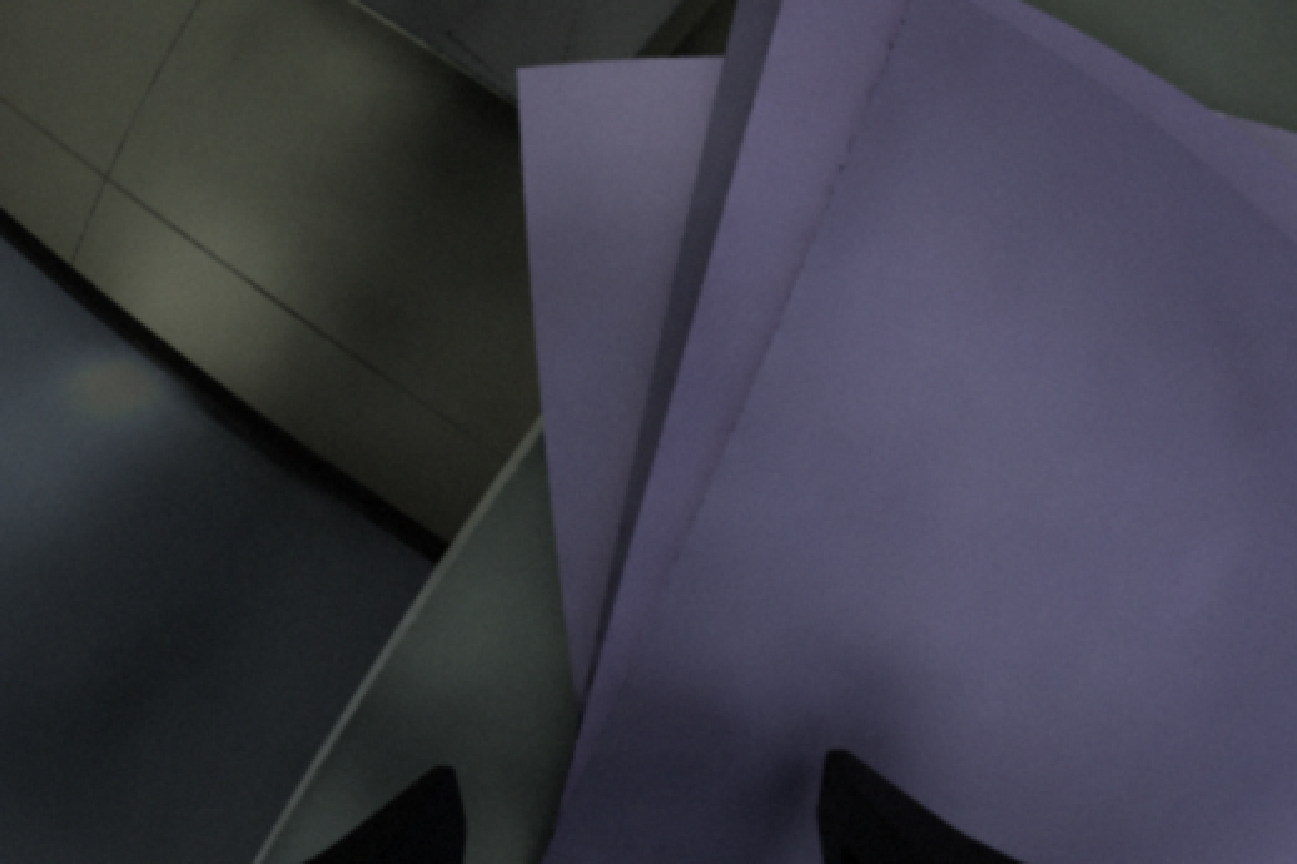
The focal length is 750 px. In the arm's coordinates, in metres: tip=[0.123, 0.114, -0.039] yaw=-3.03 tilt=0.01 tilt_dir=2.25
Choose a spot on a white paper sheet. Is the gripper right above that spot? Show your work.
White paper sheet: at (967, 552)
Going straight down, the gripper lands at: (638, 763)
Gap right in the picture ≈ 0.048 m
Gap up in the picture ≈ 0.036 m
Picture right, in the arm's axes = (cos(yaw), sin(yaw)) = (cos(-3.03), sin(-3.03)) = (-0.994, -0.111)
Picture up, in the arm's axes = (-sin(yaw), cos(yaw)) = (0.111, -0.994)
Move = gap right × picture right + gap up × picture up = 0.048 × (-0.994, -0.111) + 0.036 × (0.111, -0.994) = (-0.044, -0.041) m
Target = tip + move = (0.123, 0.114) + (-0.044, -0.041) = (0.079, 0.073) m
Length of the move = √((-0.044)² + (-0.041)²) = 0.060 m
Lined up (within 0.02 m)? 0.060 ≥ 0.02, so no
